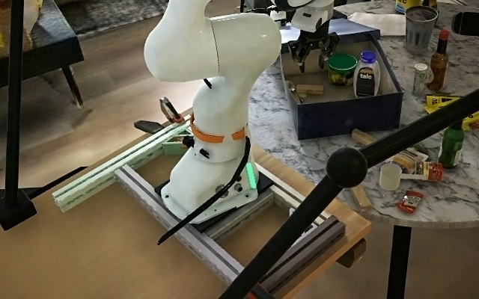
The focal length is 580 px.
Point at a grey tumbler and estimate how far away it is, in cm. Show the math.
Position in the image: (415, 17)
Opposite edges: (421, 5), (421, 53)
Apparent size = 53 - 5 = 48 px
Real size ~ 14.4 cm
Distance from the camera = focal length * real size / apparent size = 580 * 14.4 / 48 = 174.0 cm
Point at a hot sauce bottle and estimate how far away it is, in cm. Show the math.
Position in the image: (438, 75)
Opposite edges: (429, 62), (447, 66)
Apparent size = sqrt((447 - 429)**2 + (66 - 62)**2) = 18 px
Real size ~ 4.8 cm
Distance from the camera = focal length * real size / apparent size = 580 * 4.8 / 18 = 154.7 cm
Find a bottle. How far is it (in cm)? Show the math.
Position in the image: (366, 78)
Opposite edges: (353, 78), (380, 78)
Apparent size = 380 - 353 = 27 px
Real size ~ 7.2 cm
Distance from the camera = focal length * real size / apparent size = 580 * 7.2 / 27 = 154.7 cm
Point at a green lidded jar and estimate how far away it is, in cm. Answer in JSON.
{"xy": [343, 78], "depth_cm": 165.2}
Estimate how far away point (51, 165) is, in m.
2.662
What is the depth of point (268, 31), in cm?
103.8
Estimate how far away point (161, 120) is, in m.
2.851
